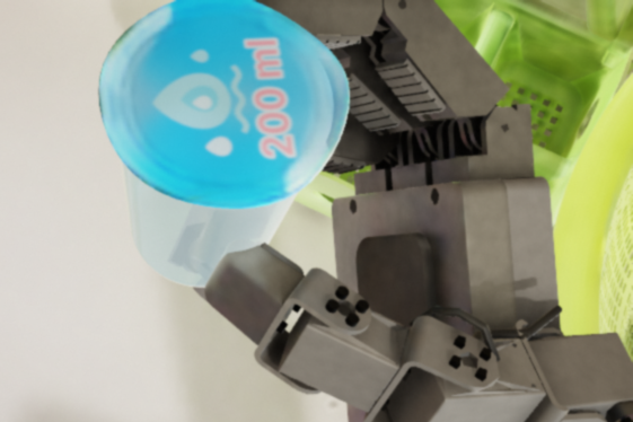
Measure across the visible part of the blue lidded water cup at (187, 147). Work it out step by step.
Physical size: about 8.1 cm
Opposite edges: (129, 229), (283, 15)
Size in pixels = sqrt((283 - 129)^2 + (229 - 15)^2) = 264 px
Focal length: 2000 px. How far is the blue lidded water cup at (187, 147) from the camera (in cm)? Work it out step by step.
Depth = focal length * physical size / size in pixels = 2000 * 8.1 / 264 = 61.4 cm
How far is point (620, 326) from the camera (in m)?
0.89
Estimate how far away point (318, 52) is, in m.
0.58
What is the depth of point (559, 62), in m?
0.98
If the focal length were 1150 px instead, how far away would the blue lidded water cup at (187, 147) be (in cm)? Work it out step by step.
Depth = focal length * physical size / size in pixels = 1150 * 8.1 / 264 = 35.3 cm
